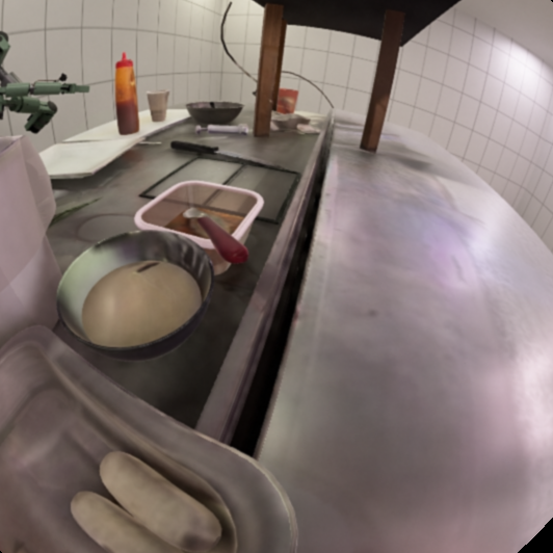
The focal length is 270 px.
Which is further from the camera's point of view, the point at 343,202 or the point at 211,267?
the point at 343,202

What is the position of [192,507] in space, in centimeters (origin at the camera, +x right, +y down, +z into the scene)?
(-2.9, 8.6, 7.0)

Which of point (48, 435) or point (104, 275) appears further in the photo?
point (104, 275)

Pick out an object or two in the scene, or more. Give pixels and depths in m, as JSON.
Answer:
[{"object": "dark round bowl", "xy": [172, 285], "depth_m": 0.201}, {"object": "white rectangular platter", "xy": [99, 154], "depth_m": 0.467}, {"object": "black handled knife", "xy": [210, 150], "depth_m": 0.500}]

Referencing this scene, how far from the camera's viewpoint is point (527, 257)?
296 millimetres

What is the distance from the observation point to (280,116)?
2.462ft

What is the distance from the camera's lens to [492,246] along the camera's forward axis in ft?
0.961

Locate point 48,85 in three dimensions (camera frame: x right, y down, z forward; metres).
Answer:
(-0.686, -0.570, 0.447)

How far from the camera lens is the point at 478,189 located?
51.2 centimetres

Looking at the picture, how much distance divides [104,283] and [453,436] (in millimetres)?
272

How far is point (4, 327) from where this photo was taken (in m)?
0.122

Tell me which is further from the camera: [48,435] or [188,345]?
[188,345]

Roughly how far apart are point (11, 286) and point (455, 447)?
0.303m

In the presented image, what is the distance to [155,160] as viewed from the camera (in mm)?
471

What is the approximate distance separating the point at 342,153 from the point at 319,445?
501mm

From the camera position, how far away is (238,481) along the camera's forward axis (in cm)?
6.6

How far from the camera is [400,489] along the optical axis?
0.095 m

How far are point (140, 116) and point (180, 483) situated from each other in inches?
42.19
